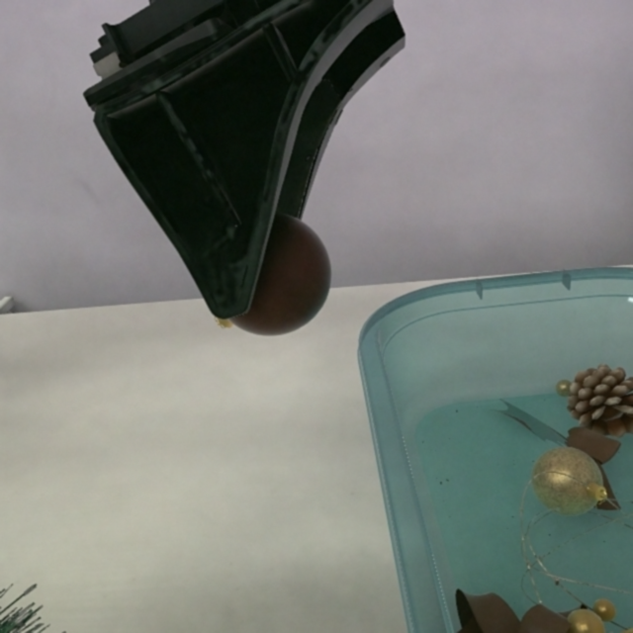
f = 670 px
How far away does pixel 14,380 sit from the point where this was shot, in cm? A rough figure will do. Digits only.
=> 60
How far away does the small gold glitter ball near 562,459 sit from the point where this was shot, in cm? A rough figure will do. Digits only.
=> 38
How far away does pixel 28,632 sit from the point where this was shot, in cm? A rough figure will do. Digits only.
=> 21
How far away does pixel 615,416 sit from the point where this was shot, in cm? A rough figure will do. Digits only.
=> 44
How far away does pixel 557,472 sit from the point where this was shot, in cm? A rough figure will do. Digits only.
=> 37
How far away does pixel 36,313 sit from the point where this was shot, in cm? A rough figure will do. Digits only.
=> 73
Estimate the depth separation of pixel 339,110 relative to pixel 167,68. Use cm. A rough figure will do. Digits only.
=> 7
